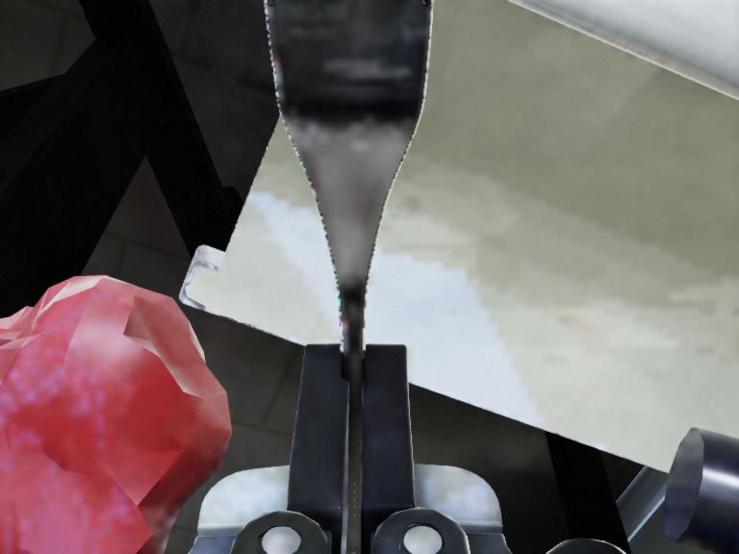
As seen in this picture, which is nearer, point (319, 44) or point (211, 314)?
point (319, 44)

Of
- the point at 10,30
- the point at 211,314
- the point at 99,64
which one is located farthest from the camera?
the point at 211,314

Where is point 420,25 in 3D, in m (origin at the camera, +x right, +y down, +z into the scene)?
(0.006, -0.032, 0.109)

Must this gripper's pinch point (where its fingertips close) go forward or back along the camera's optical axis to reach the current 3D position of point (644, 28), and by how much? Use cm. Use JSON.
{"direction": "forward", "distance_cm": 3.3}

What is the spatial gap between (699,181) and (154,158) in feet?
2.678

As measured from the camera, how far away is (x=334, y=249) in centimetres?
12.2

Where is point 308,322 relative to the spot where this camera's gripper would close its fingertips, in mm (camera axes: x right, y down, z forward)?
(-23, 0, 206)

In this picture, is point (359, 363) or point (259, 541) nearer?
point (259, 541)

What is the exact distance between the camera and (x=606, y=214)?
0.322 m

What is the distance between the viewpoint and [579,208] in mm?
321

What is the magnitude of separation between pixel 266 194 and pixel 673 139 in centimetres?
15.0

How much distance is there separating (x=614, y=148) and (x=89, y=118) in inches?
22.25

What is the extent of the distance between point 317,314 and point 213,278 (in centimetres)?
4.4

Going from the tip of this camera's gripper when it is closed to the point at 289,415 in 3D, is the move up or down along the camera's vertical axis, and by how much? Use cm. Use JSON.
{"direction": "down", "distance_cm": 21.6}

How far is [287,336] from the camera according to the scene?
357mm

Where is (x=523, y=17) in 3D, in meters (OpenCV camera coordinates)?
(0.051, -0.086, 0.283)

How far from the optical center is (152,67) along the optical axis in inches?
37.23

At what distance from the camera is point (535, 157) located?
31.0cm

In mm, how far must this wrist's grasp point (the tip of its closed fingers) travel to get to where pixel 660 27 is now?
101

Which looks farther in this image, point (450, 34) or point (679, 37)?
point (450, 34)

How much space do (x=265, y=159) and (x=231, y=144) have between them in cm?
90.1

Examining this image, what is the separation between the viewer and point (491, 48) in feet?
0.946

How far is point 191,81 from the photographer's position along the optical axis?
114.1 centimetres

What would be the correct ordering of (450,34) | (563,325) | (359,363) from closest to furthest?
(359,363) → (450,34) → (563,325)

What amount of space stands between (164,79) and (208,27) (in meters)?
0.162

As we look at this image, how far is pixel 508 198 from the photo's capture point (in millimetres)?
319

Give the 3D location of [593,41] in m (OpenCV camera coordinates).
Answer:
(0.075, -0.079, 0.286)
